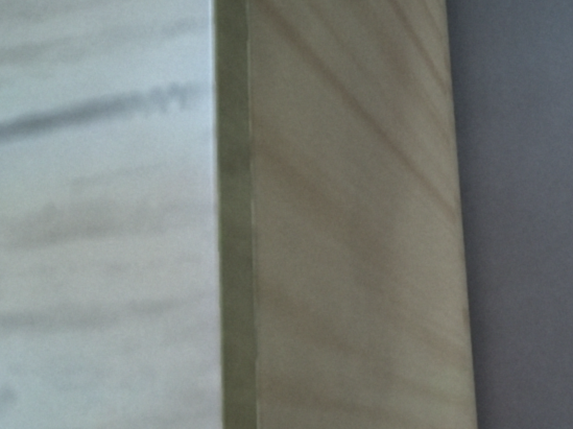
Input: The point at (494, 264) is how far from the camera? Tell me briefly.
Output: Around 0.327 meters.
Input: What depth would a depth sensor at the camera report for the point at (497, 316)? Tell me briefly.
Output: Looks like 0.323 meters.
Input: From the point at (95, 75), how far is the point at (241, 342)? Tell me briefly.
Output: Roughly 0.046 meters.
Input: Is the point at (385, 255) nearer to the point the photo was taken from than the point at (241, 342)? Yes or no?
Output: no
